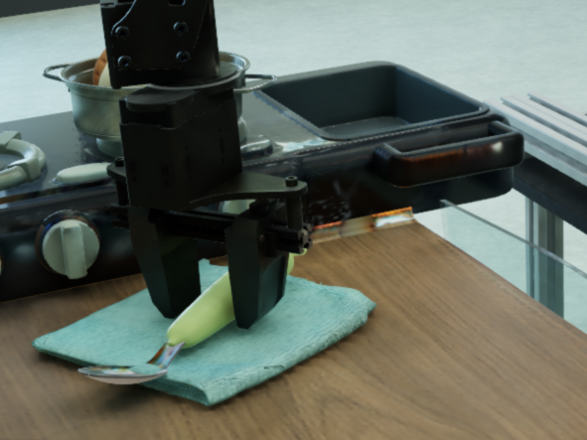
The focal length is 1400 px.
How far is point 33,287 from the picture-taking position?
68.1cm

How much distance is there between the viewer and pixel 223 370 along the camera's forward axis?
0.57m

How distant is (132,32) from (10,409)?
0.16 meters

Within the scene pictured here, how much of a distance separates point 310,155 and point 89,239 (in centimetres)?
12.6

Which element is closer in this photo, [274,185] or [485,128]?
[274,185]

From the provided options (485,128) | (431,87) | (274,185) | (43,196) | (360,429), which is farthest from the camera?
(431,87)

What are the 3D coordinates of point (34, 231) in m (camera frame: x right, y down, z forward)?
(-0.125, 0.006, 0.672)

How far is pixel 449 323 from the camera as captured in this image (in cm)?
62.2

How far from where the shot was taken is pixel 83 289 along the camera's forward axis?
2.258 ft

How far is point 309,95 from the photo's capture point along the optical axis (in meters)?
0.87

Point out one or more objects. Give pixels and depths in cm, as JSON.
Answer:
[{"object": "spoon", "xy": [190, 333], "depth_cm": 59.1}]

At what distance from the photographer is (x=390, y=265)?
69.0 cm

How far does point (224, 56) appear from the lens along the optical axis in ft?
2.51

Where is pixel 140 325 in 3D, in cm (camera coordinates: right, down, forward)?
(-6.8, 4.7, 62.4)

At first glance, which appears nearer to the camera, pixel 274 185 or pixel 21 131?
pixel 274 185

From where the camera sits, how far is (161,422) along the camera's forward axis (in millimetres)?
554

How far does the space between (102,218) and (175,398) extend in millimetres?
141

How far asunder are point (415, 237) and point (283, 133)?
96 millimetres
